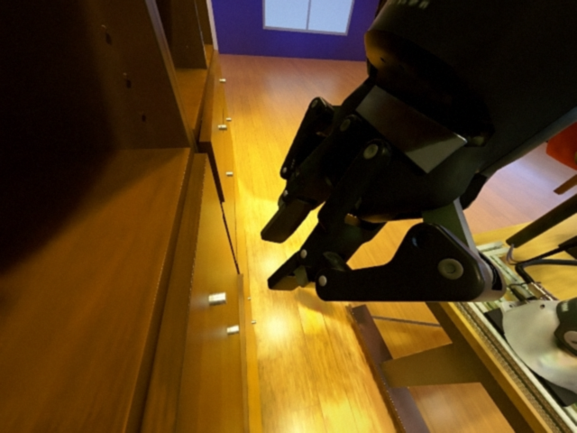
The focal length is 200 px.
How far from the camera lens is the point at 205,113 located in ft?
1.127

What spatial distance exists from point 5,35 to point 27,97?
0.156ft

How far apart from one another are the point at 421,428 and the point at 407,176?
123.4 centimetres

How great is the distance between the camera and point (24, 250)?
5.46 inches

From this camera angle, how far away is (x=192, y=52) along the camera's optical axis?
46.0 cm

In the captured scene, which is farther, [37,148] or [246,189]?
[246,189]

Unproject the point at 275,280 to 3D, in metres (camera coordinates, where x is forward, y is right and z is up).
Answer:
(0.124, -0.008, -0.040)

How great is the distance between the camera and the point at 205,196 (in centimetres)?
22.2

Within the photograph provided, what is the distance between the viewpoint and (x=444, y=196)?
6.2 centimetres

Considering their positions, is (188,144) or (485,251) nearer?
(188,144)

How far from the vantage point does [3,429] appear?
0.084 meters

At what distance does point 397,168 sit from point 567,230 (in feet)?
4.059

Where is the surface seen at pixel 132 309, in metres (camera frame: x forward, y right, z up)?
(0.119, -0.094, -0.056)

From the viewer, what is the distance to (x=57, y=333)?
0.355 ft

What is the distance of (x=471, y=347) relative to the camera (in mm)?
494

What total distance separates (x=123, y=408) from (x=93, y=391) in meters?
0.018

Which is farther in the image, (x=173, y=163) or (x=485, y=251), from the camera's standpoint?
(x=485, y=251)
